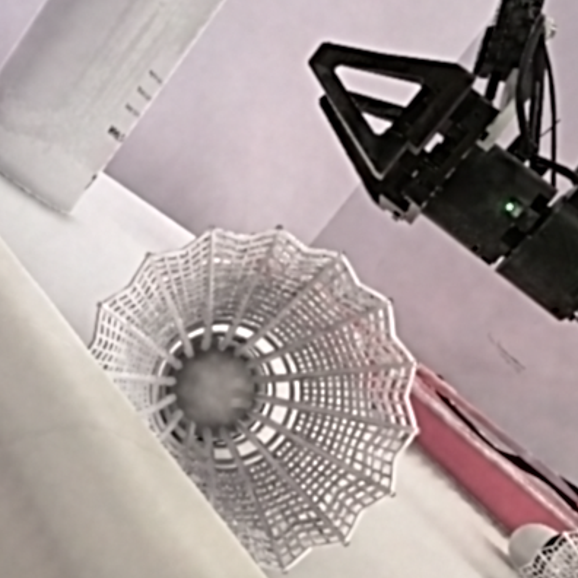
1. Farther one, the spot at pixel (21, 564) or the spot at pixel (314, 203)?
Of the spot at pixel (21, 564) and the spot at pixel (314, 203), the one with the larger depth is the spot at pixel (314, 203).
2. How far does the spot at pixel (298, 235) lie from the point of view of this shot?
Seen from the camera, the spot at pixel (298, 235) lies at a depth of 107.0 cm.
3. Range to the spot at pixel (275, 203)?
From the viewpoint of this photo, the spot at pixel (275, 203) is 100.6 cm away.
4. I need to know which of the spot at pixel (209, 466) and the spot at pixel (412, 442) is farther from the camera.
Comparing how far the spot at pixel (209, 466) and the spot at pixel (412, 442) are from the camera, the farther is the spot at pixel (412, 442).
